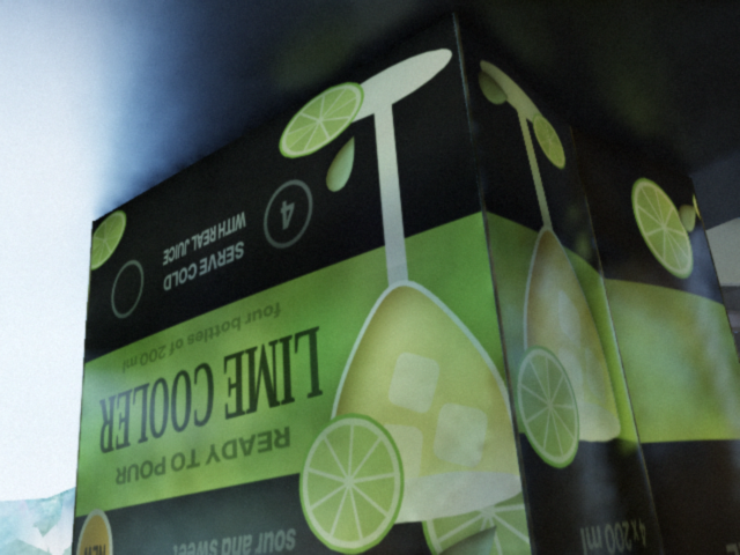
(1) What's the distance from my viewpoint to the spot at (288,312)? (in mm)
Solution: 142
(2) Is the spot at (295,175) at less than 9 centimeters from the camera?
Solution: no
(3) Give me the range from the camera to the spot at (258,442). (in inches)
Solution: 5.5
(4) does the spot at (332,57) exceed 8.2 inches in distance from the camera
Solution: no
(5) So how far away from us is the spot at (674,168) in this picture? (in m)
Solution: 0.206
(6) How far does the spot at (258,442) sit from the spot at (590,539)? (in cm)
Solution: 5.6
